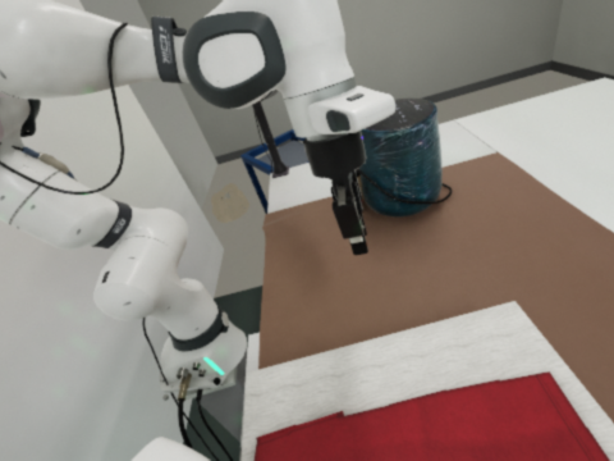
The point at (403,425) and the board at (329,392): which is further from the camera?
board at (329,392)
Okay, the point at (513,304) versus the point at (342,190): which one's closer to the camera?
point at (342,190)
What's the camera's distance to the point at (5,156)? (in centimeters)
49.1
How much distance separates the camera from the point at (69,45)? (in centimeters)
37.0
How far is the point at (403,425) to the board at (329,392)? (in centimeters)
11.4
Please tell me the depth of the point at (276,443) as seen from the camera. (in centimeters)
42.1
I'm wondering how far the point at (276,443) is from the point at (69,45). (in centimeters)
53.5
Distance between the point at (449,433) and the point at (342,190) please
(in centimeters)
32.4
